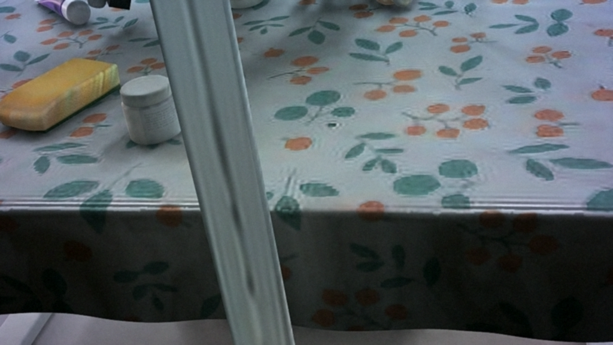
| d(the yellow sponge at column 75, row 90, point column 47, row 79) (inches) | 2 |
| the yellow sponge at column 75, row 90 depth (from camera) (inches) | 32 |
| 3D distance between point column 515, row 82 and point column 137, row 180 (inches) | 14 |
| point column 65, row 323 to point column 96, row 38 dist (inches) | 31 |
| point column 482, row 5 depth estimate (inches) | 37 |
| depth reading for point column 515, row 82 (inches) | 30 |
| camera-to-point column 96, row 38 distance (inches) | 40 |
